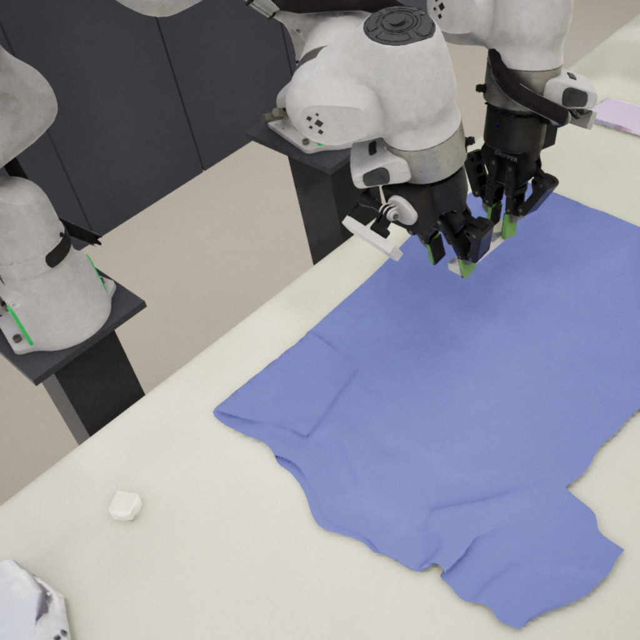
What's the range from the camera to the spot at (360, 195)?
Around 0.989 m.
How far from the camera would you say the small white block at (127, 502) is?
About 1.058 m from the camera.
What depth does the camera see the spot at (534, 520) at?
Approximately 0.957 m.
